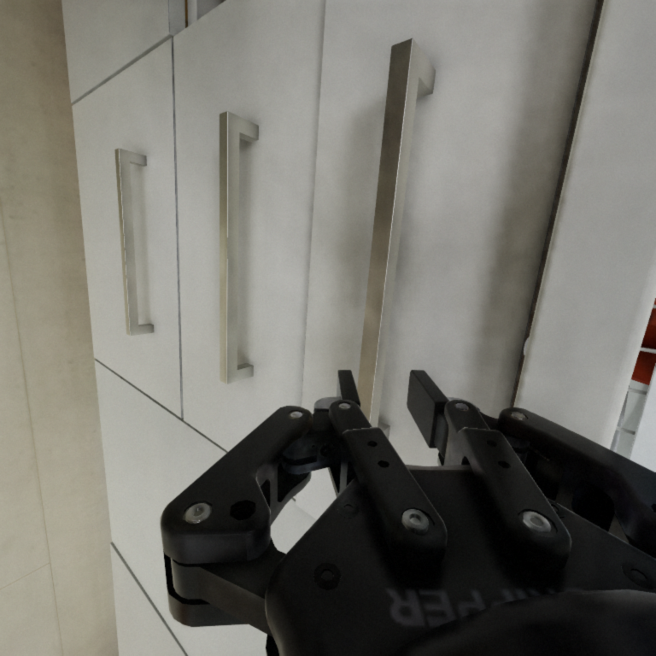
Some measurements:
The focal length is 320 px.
Find the depth of the cupboard door at (x=137, y=619).
A: 18.9 cm
B: 129.6 cm
C: 35.9 cm
D: 68.2 cm

D

between the white drawer at (x=114, y=222) and the surface at (x=641, y=430) which is further from camera
A: the surface at (x=641, y=430)
B: the white drawer at (x=114, y=222)

B

From where the camera is, is the surface at (x=230, y=387) the more distant one compared to the surface at (x=523, y=424)?
A: Yes
B: No

A

Judging by depth only, is the surface at (x=98, y=547) nearer to the viewer than the surface at (x=652, y=279)?
A: Yes
B: No

B

Can you tell how far the surface at (x=117, y=71) is from the camera?
A: 22.2 cm
B: 42.9 cm
C: 11.4 cm

B

Depth estimate for the surface at (x=616, y=32), please.
A: 12.2 cm
B: 6.8 cm

A

